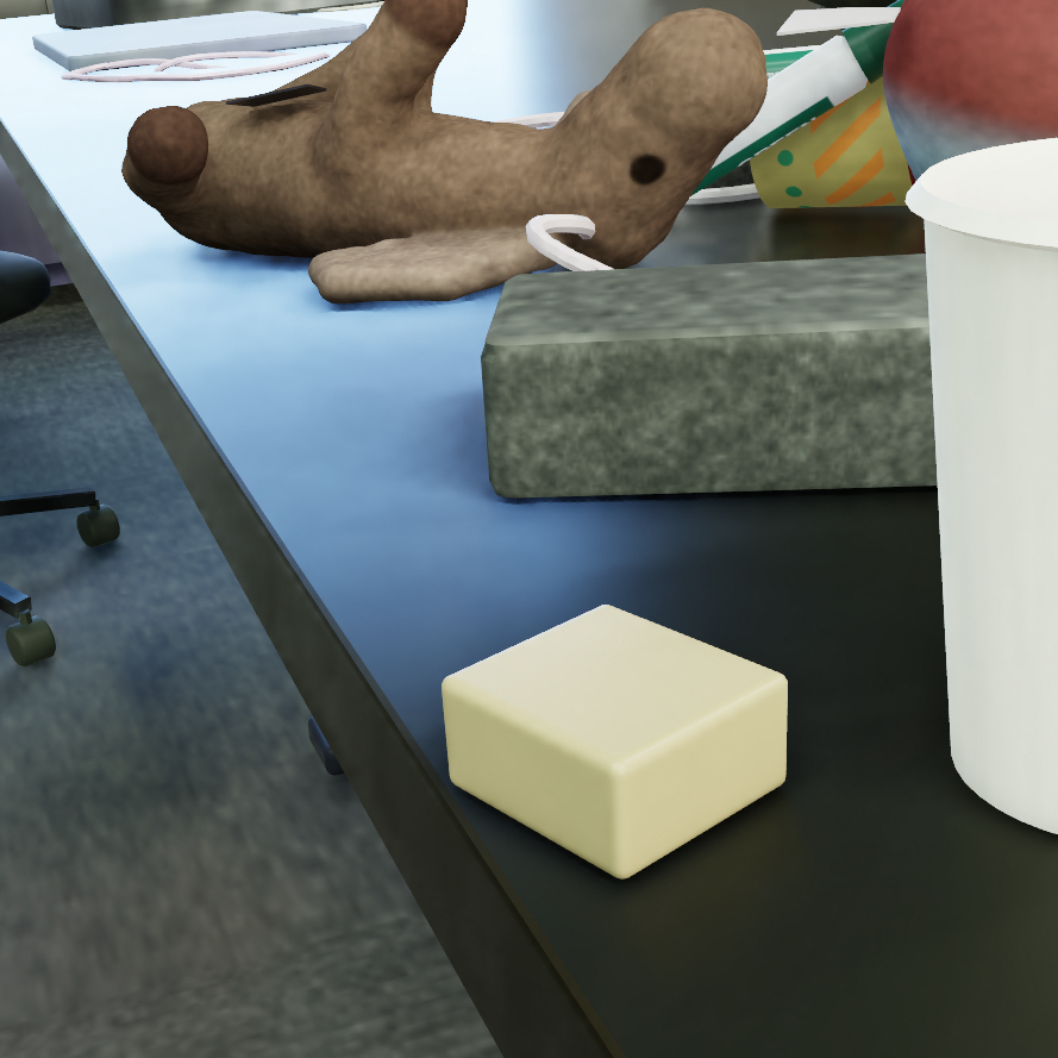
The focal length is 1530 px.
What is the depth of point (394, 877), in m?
1.431
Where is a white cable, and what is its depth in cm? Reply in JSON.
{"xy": [539, 223], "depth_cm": 39.2}
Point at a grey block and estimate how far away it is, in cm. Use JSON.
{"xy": [849, 395], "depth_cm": 26.9}
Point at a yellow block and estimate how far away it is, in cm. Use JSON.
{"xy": [624, 752], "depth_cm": 17.2}
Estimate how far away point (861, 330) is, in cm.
26.5
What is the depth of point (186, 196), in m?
0.465
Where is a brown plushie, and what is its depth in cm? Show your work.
Position in the image: (335, 180)
Opposite edges: (126, 151), (721, 151)
Size in pixels = 721 - 126 = 595 px
Physical size ≈ 16.6 cm
Distance from the camera = focal length · physical size / size in pixels = 1530 · 16.6 / 595 = 42.7 cm
